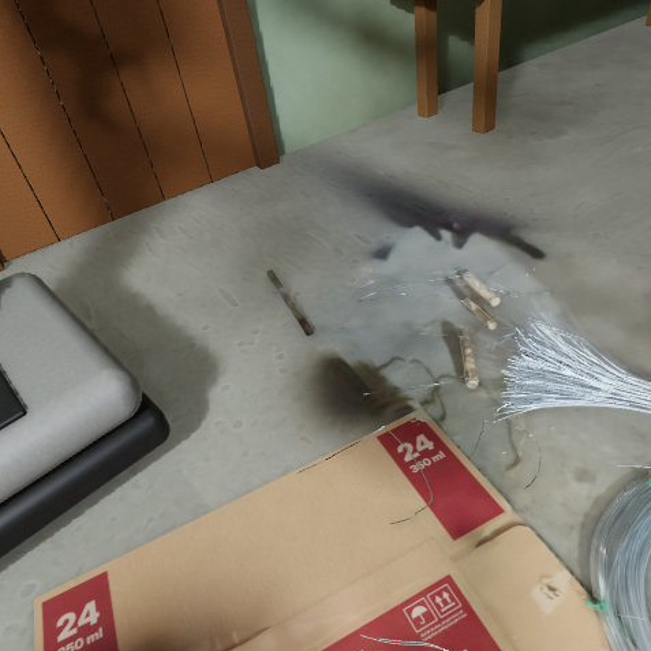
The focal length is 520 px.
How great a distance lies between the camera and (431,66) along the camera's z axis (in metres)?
1.726

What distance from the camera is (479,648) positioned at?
55.4 centimetres

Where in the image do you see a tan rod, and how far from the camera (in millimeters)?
[471, 381], 834 millimeters

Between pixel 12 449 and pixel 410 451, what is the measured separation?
0.522 m

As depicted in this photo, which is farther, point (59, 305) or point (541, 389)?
point (59, 305)

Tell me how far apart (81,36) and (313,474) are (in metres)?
1.212

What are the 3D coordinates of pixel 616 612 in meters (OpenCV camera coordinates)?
(0.308, 0.304, 0.558)

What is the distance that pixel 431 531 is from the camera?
0.662m

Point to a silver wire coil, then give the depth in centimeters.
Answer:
(612, 568), 58.9 centimeters

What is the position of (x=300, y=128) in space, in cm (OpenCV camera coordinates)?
(-8.2, -65.2, 174.5)

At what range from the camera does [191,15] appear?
1390 mm

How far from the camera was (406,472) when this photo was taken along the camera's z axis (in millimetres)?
732

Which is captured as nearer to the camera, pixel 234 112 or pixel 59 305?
pixel 59 305

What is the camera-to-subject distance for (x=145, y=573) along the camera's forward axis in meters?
0.672

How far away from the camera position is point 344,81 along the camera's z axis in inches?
68.85

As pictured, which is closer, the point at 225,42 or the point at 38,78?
the point at 38,78

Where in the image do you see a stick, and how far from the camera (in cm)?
(281, 292), 110.7 cm

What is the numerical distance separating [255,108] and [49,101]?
56.0 cm

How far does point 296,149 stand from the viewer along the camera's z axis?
5.816ft

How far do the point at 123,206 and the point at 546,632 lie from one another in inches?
56.76
